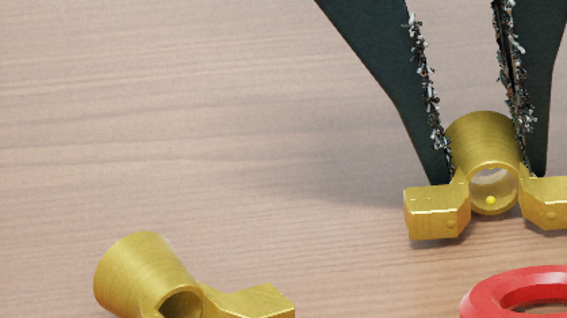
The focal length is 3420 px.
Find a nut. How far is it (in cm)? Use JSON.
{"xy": [424, 206], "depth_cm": 77.3}
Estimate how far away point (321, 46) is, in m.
0.930
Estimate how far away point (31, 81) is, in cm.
91.3
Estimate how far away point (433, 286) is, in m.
0.755
